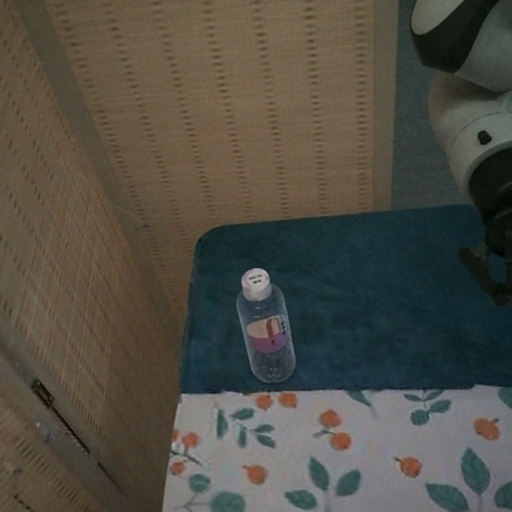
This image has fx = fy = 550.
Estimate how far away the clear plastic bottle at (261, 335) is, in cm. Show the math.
Physical size ≈ 5.5 cm
Endpoints: (244, 339), (289, 329)
Size in the image = √((289 − 244)² + (339 − 329)²) = 46 px
Distance = focal length × physical size ÷ size in the image = 550 × 5.5 ÷ 46 = 65.8 cm
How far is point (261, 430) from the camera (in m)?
0.660
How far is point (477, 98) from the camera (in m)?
0.568
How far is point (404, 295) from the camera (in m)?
0.771
